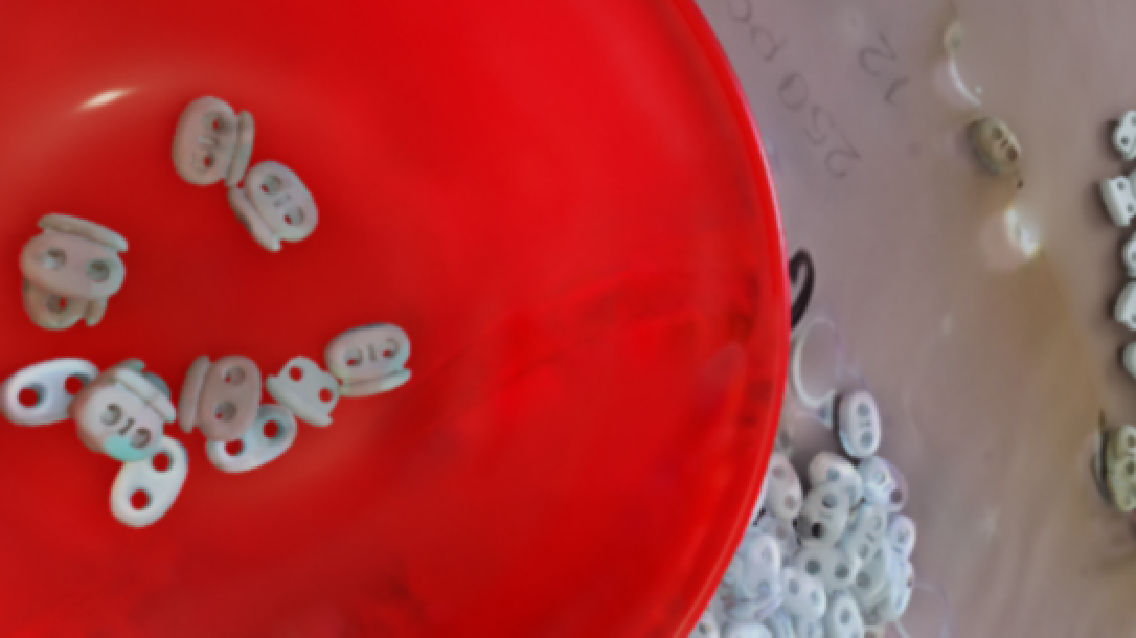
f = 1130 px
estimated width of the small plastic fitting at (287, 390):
0.017 metres
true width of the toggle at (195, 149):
0.020 metres
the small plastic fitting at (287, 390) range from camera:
0.300 metres
